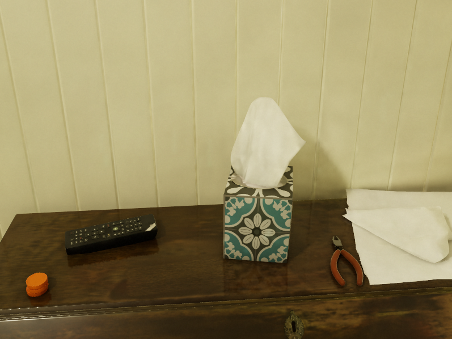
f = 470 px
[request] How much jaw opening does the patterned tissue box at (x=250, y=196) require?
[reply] 11.4 cm.
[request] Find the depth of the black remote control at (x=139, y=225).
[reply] 86.6 cm.
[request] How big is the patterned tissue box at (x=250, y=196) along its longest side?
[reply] 27.5 cm.
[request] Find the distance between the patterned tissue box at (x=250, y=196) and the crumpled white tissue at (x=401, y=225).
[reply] 31.5 cm.
